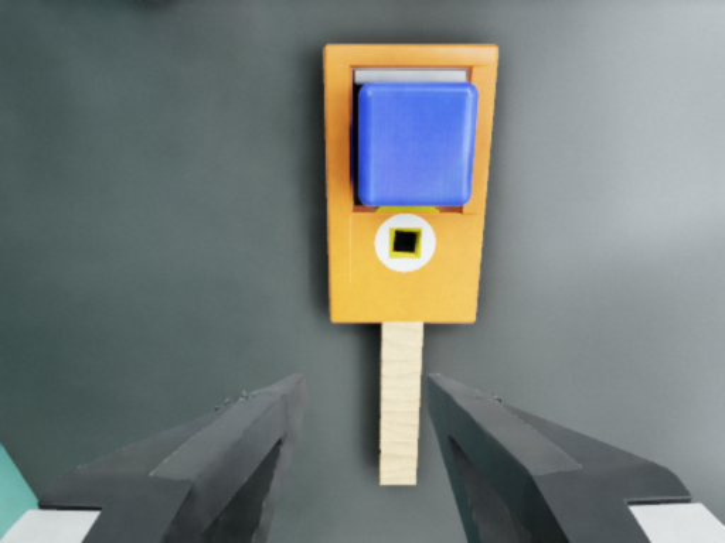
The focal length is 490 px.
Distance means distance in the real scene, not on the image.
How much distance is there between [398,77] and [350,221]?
0.06 meters

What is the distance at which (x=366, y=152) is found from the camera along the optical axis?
0.16 metres

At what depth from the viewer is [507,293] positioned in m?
0.23

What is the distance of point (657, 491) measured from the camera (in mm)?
78

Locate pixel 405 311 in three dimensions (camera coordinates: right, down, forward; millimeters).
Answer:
(19, 18, 212)

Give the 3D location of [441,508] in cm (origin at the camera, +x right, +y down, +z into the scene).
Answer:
(4.3, 13.0, 26.8)

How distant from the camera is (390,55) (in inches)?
7.00

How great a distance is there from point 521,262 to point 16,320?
237mm

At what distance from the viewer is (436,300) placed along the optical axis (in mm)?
210

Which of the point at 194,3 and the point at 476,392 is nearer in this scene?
the point at 476,392

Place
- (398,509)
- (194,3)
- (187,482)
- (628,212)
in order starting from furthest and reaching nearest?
(398,509), (628,212), (194,3), (187,482)

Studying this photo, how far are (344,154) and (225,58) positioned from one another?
0.06 metres

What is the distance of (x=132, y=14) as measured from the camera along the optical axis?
187mm

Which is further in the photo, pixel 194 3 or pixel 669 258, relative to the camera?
pixel 669 258

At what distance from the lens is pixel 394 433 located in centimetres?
23.4

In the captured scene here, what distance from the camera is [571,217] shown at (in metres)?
0.21

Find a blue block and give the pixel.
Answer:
(439, 126)

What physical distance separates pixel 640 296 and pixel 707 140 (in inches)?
2.79
